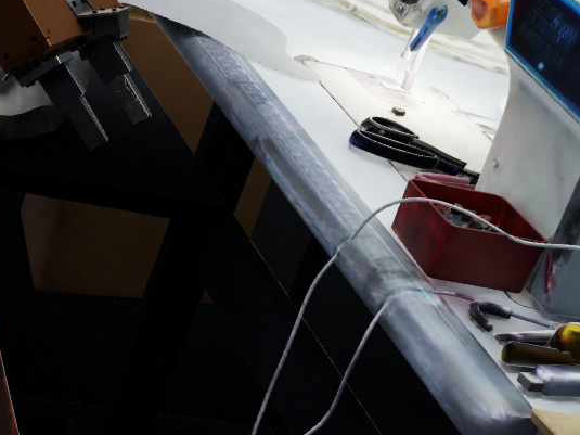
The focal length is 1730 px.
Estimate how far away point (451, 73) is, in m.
1.976
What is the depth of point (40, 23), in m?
1.264
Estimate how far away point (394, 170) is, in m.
1.575
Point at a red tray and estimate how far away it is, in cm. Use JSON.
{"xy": [451, 252], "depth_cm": 135.2}
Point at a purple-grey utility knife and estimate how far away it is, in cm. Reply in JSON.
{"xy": [578, 387], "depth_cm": 123.6}
